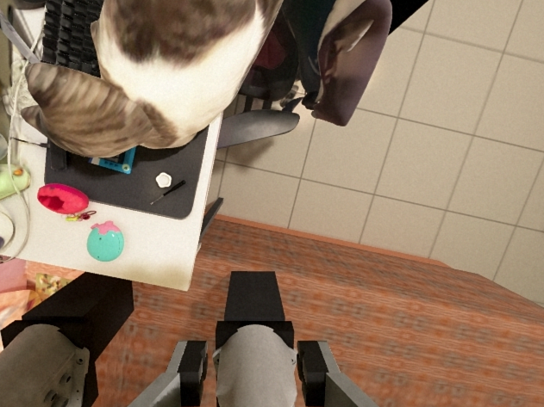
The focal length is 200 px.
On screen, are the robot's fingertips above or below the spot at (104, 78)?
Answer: below
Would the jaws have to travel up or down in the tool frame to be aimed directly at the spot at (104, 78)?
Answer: up
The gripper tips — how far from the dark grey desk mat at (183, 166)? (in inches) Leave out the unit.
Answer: 13.5
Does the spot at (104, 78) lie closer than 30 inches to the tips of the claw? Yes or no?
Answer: yes
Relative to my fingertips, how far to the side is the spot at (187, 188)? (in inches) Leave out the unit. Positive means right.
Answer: -5.1
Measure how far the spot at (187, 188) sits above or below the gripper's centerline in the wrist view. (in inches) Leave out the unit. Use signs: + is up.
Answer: +1.7
